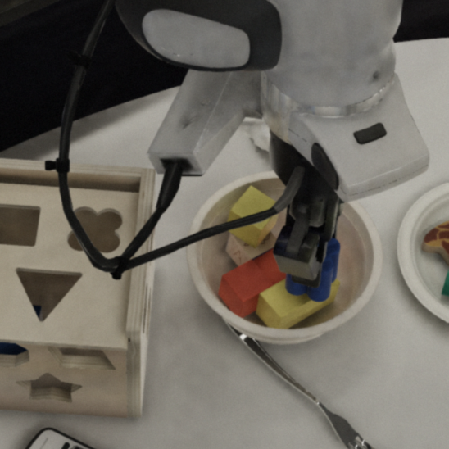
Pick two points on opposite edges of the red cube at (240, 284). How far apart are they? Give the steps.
True size ≈ 3.4 cm
Opposite edges: (230, 271), (257, 304)
Size in the image = √((257 − 230)² + (304 − 271)²) = 43 px
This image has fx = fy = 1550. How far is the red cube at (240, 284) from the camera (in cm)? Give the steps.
Distance = focal length × true size ÷ size in the image = 1550 × 3.4 ÷ 43 = 122.6 cm
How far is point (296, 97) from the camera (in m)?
0.993
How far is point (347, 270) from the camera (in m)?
1.269
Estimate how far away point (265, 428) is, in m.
1.209
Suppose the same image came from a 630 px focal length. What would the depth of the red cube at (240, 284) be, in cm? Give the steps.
Distance = focal length × true size ÷ size in the image = 630 × 3.4 ÷ 43 = 49.8 cm
